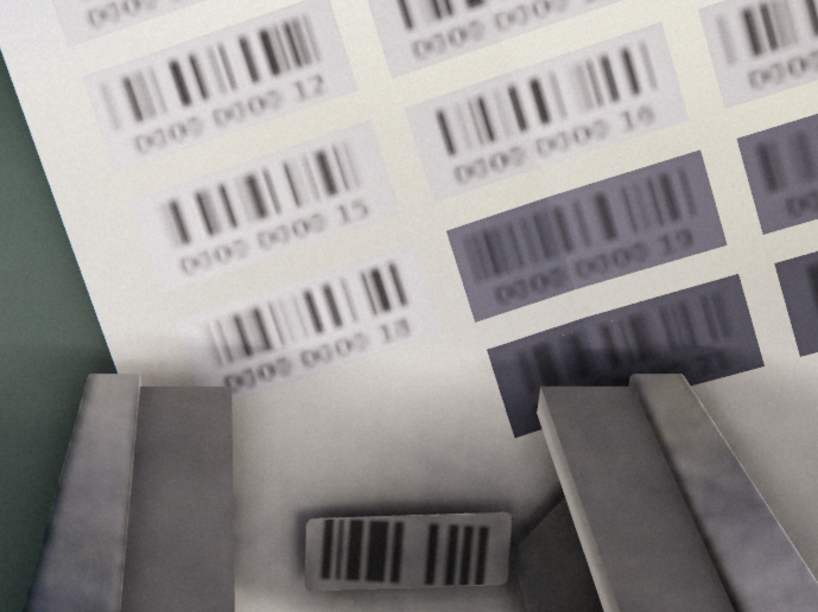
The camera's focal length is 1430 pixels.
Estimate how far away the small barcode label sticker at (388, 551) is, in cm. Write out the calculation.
Physical size ≈ 1.8 cm
Edge pixels: (305, 554), (510, 548)
Size in the image = sqrt((510 - 305)^2 + (554 - 548)^2) = 205 px
Distance from the camera = focal length * physical size / size in the image = 1430 * 1.8 / 205 = 12.6 cm
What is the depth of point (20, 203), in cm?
12.6
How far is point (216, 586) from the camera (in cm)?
9.6
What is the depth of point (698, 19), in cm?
11.9
